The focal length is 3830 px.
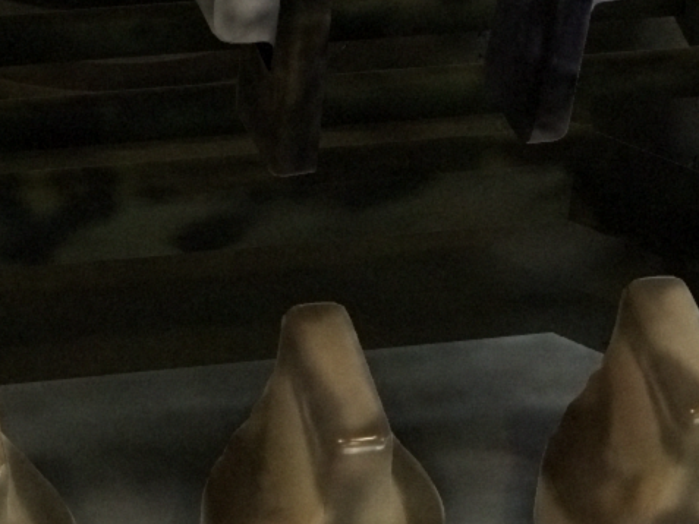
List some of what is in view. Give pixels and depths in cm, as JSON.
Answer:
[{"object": "hob knob", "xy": [273, 504], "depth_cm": 66.5}]

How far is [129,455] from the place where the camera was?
2.323 ft

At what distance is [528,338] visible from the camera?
2.441 feet

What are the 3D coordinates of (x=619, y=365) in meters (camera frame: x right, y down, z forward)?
(0.048, 0.019, 0.687)

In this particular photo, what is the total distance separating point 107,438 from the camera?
28.01 inches

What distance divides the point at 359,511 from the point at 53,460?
7.7 cm

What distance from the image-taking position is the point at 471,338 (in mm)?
742

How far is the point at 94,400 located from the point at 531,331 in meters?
0.088

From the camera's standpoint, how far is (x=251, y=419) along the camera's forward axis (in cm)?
68.2

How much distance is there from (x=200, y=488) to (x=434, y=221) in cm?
6.7

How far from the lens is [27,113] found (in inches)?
28.13

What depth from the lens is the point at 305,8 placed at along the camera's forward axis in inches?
23.87

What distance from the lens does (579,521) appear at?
68.0cm

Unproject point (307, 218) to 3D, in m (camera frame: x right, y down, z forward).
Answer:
(-0.008, -0.008, 0.710)
